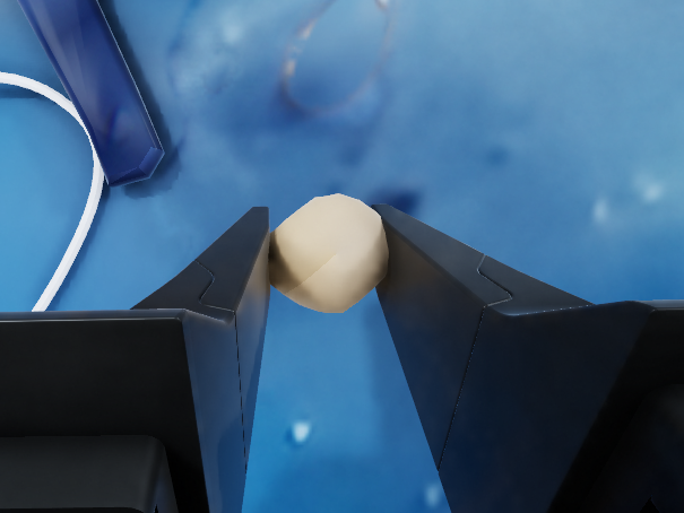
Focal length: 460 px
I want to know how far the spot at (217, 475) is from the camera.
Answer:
Roughly 5.6 centimetres.
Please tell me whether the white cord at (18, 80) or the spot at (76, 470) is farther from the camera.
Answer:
The white cord at (18, 80), by depth.
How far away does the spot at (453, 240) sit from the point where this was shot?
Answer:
It's roughly 9.0 centimetres from the lens.
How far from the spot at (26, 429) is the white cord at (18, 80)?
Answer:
~16.0 centimetres
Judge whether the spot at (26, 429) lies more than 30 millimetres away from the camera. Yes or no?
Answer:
Yes
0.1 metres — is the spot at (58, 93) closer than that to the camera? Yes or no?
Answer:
No
